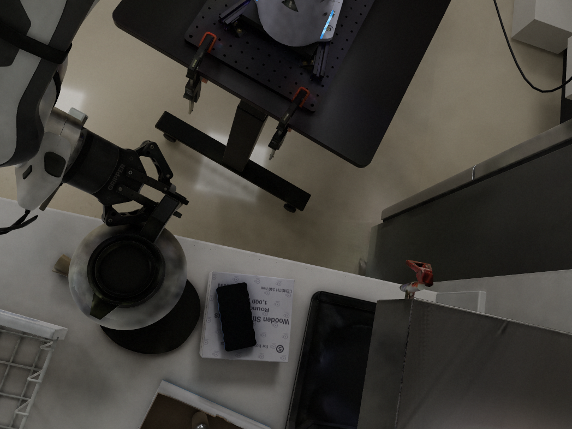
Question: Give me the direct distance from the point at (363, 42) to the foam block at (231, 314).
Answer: roughly 65.5 cm

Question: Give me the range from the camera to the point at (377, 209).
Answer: roughly 193.0 cm

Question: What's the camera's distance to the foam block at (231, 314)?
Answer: roughly 81.3 cm

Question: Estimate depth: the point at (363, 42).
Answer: roughly 106.2 cm

